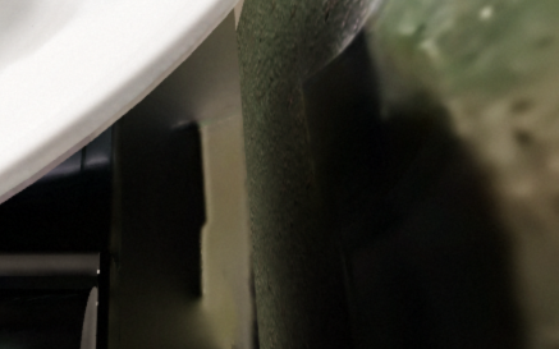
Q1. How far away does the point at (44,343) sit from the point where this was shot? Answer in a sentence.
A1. That's 10.6cm.

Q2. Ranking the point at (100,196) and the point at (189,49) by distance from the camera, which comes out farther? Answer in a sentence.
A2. The point at (100,196) is further.

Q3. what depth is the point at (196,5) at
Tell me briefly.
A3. 6.9cm, roughly.

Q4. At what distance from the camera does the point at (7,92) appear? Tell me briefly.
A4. 10.6cm or so.

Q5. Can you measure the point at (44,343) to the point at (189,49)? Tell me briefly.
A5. About 10.4cm apart.

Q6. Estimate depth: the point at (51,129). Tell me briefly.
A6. Around 5.2cm.

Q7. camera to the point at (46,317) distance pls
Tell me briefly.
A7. Roughly 11.3cm from the viewpoint.

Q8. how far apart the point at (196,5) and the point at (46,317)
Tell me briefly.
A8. About 11.0cm.

